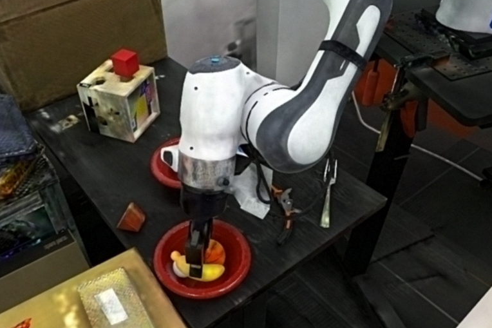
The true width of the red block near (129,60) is 6.2 cm.
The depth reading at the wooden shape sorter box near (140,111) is 116.4 cm.
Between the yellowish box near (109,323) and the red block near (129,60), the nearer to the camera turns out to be the yellowish box.
